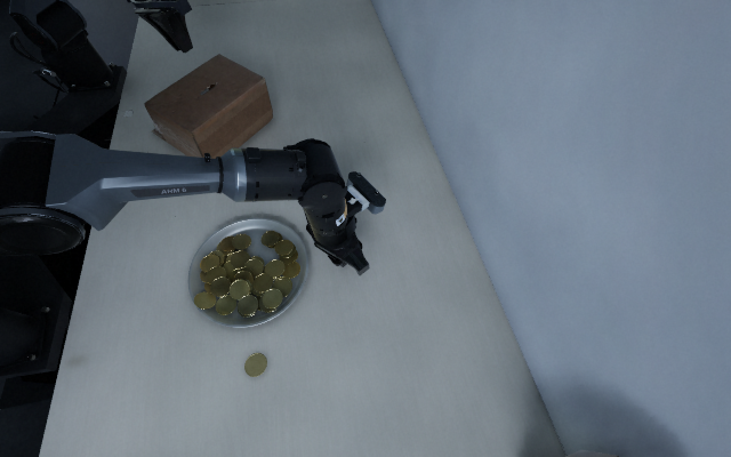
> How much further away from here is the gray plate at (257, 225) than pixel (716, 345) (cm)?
The gray plate at (257, 225) is farther by 36.4 cm.
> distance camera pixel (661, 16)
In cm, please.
Estimated at 25.1 cm.
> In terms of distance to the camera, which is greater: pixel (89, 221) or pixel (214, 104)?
My answer is pixel (214, 104).
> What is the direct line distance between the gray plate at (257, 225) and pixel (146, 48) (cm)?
Straight line: 65.6 cm.
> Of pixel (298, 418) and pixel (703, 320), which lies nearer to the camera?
pixel (703, 320)
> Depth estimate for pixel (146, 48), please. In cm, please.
The camera is 87.3 cm from pixel (146, 48).
